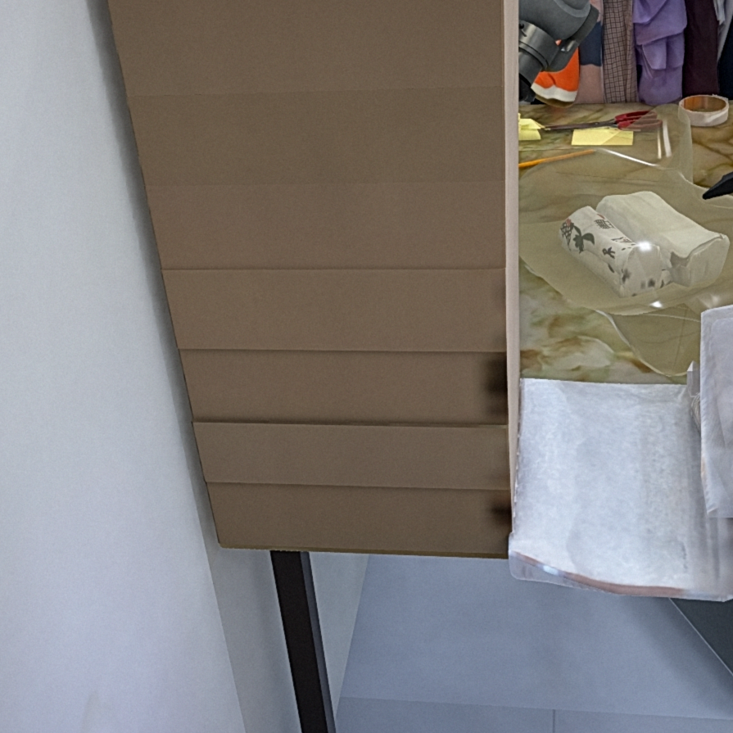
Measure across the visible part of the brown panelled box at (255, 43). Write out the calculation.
True size ~ 31.8 cm
Endpoints: (118, 55), (510, 22)
Apparent size = sqrt((510 - 118)**2 + (55 - 22)**2) = 393 px
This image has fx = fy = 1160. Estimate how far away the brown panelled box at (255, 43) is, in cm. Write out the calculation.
Depth = focal length * true size / apparent size = 1160 * 31.8 / 393 = 93.9 cm
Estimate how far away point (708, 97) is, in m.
2.098
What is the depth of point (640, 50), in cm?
210.6
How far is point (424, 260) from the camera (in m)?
1.015
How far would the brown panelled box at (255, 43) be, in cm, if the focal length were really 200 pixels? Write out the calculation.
Depth = focal length * true size / apparent size = 200 * 31.8 / 393 = 16.2 cm
